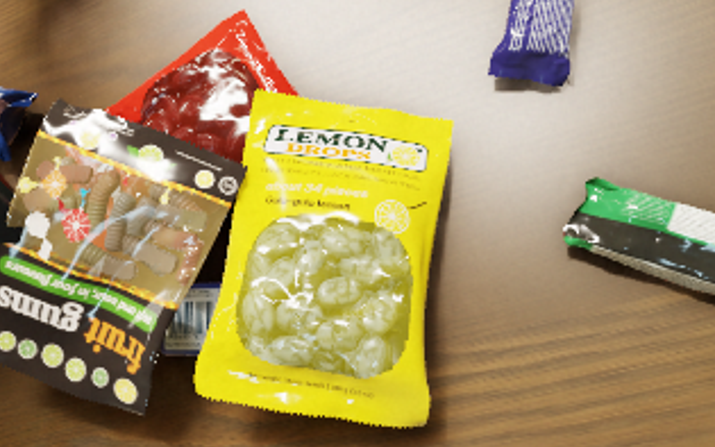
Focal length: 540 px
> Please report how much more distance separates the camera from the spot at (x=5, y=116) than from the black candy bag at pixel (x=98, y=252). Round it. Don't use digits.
Eight centimetres.
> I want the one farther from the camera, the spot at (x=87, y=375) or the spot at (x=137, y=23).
The spot at (x=137, y=23).
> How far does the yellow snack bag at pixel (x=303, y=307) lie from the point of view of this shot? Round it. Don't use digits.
Twenty-five centimetres.
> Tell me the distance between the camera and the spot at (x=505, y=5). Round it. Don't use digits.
Thirty-one centimetres.
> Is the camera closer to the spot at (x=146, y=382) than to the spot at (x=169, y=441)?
Yep.
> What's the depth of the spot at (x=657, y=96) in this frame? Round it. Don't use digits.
Twenty-eight centimetres.
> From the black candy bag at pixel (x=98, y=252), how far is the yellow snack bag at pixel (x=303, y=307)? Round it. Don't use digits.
Twelve centimetres.
